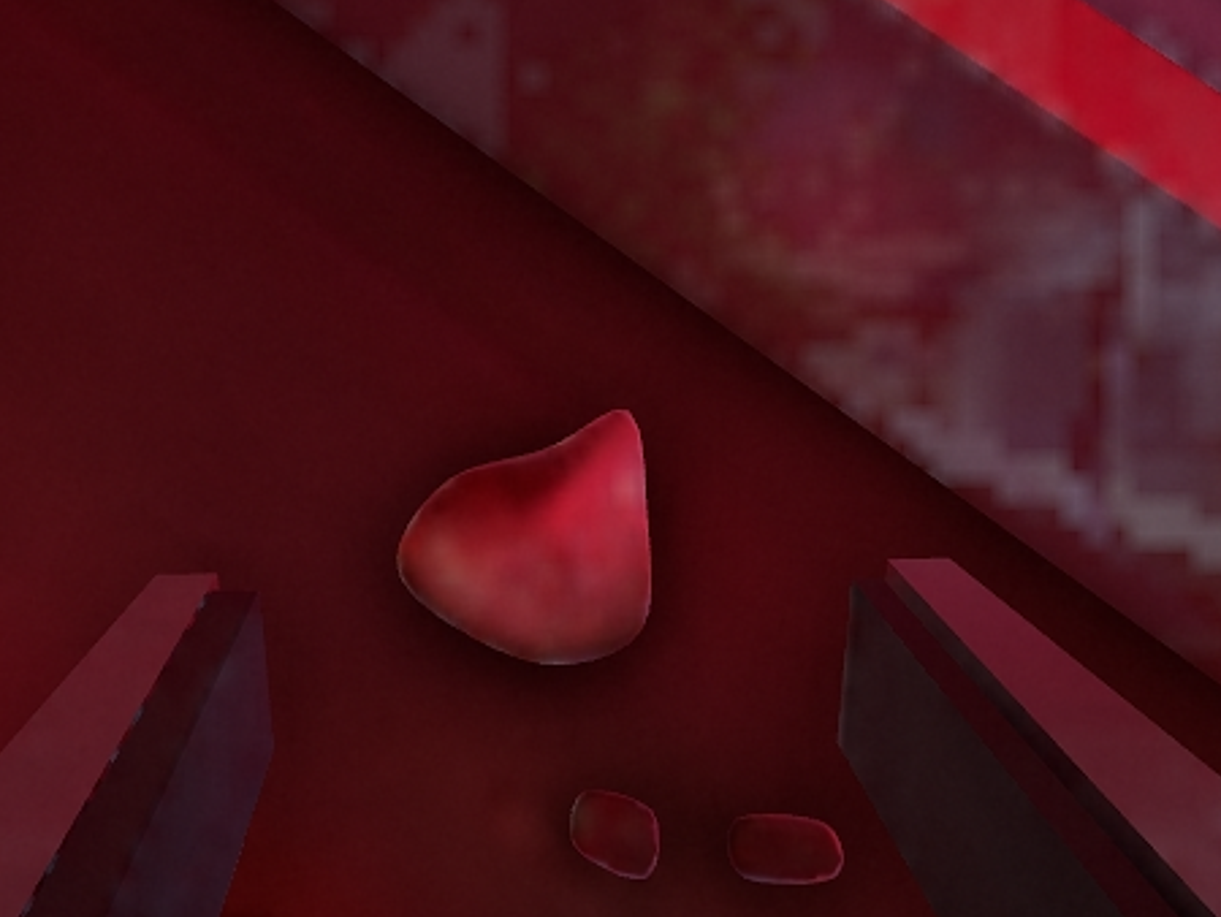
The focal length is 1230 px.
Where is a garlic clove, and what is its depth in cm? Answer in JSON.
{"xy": [506, 543], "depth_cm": 9.8}
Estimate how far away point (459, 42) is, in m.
0.102
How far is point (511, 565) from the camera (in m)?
0.098
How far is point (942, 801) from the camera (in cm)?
6.5
